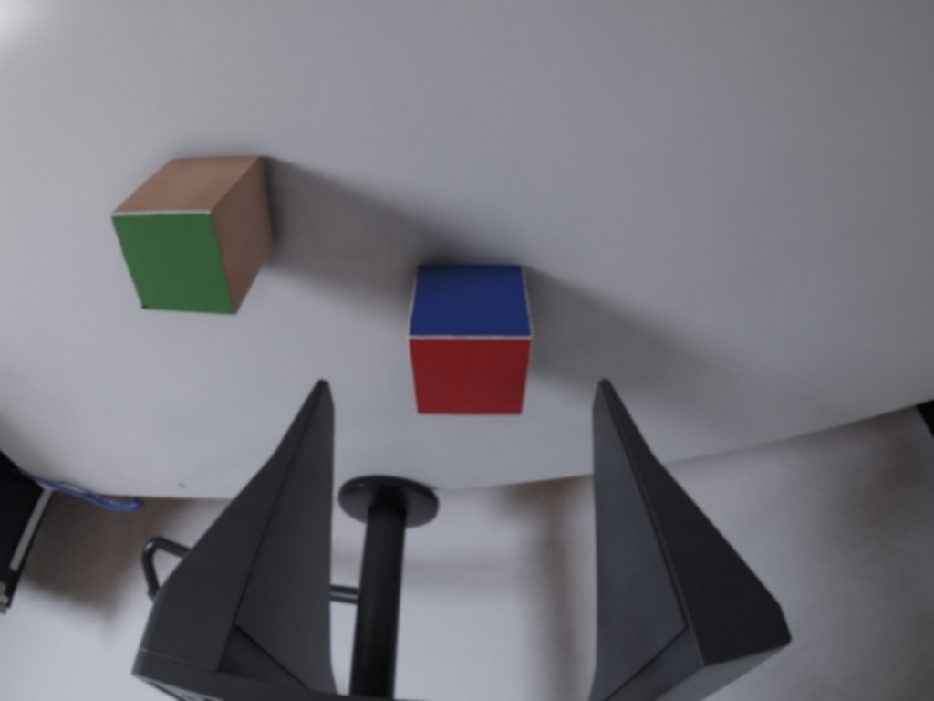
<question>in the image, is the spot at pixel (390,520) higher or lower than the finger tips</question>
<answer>lower</answer>
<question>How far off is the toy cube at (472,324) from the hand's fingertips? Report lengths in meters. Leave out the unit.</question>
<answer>0.033</answer>
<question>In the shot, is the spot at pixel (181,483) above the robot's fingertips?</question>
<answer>no</answer>
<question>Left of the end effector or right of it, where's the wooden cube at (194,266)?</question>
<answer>left</answer>
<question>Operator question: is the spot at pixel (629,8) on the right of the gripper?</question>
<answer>yes</answer>
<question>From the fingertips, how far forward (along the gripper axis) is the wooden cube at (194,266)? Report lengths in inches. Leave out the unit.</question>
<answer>0.9</answer>
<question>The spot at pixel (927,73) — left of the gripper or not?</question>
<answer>no</answer>
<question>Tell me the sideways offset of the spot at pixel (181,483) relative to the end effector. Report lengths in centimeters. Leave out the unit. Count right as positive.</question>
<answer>-22.0</answer>
